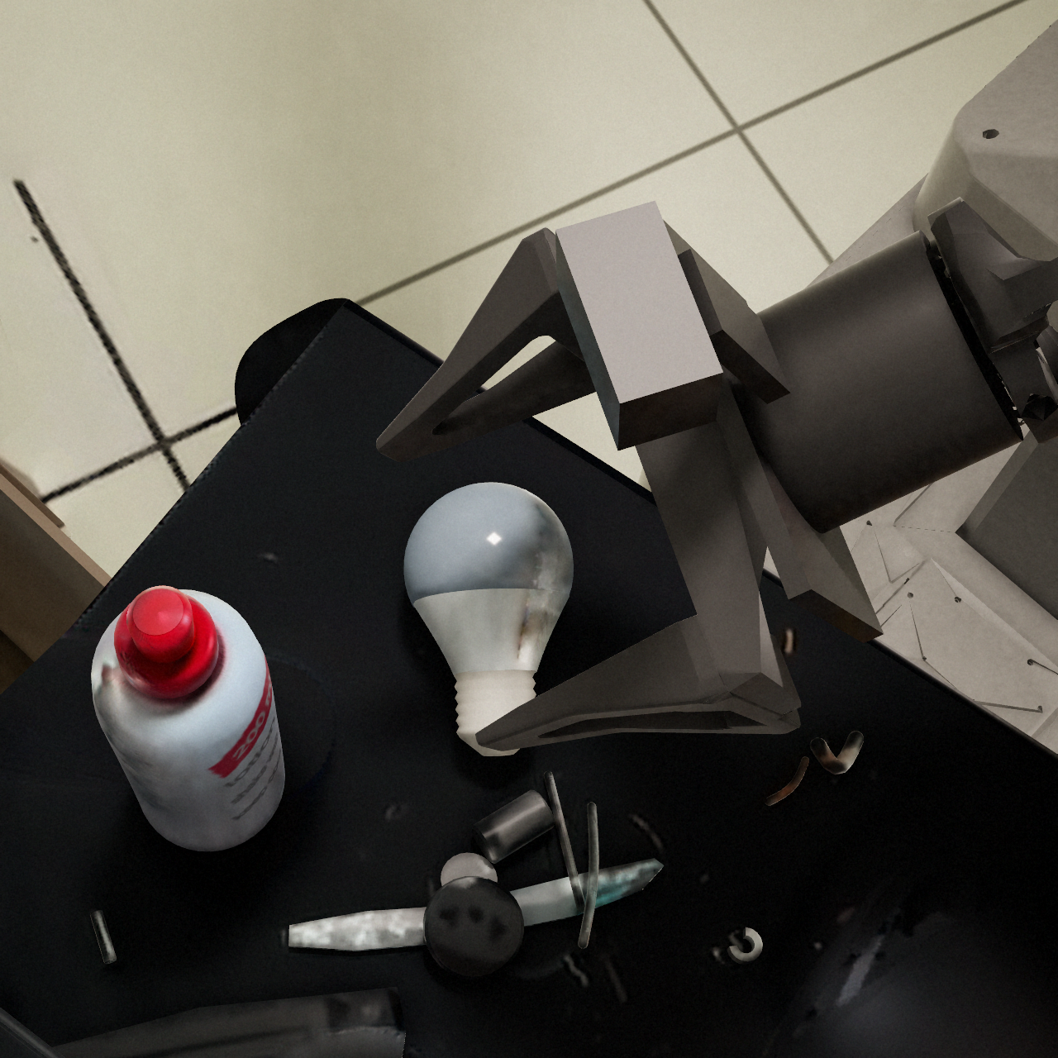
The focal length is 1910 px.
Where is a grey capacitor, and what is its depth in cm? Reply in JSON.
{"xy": [518, 826], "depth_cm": 59.7}
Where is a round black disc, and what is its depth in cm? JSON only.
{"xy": [470, 936], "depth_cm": 58.3}
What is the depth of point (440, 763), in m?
0.617
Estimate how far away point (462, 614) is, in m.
0.594
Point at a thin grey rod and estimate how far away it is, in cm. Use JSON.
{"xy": [589, 903], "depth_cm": 59.3}
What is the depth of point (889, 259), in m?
0.454
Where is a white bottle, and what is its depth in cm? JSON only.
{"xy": [169, 755], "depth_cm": 50.2}
